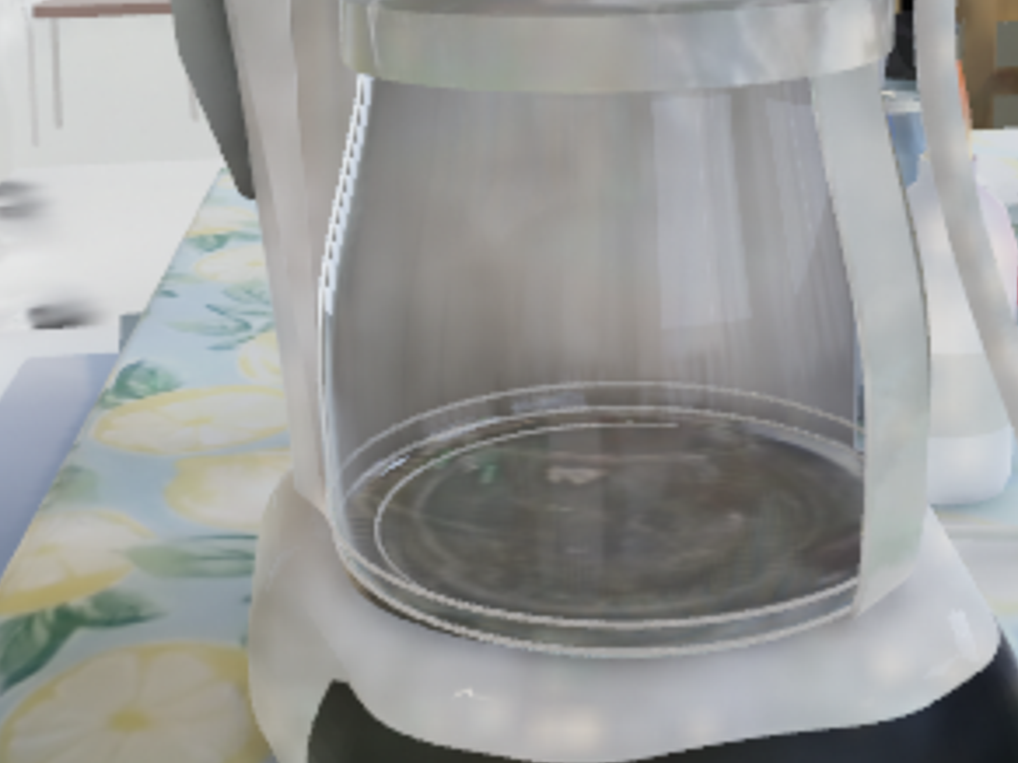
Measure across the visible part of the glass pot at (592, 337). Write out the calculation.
Actual size ≈ 13.3 cm
Opposite edges: (318, 301), (926, 301)
Size in pixels = 926 - 318 = 608 px
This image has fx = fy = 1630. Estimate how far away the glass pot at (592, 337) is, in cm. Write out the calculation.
Distance from the camera = focal length × actual size / size in pixels = 1630 × 13.3 / 608 = 35.7 cm
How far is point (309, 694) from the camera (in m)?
0.372
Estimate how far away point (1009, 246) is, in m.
0.531
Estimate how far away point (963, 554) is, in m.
0.507
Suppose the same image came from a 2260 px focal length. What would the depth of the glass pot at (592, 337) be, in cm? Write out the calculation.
Distance from the camera = focal length × actual size / size in pixels = 2260 × 13.3 / 608 = 49.4 cm
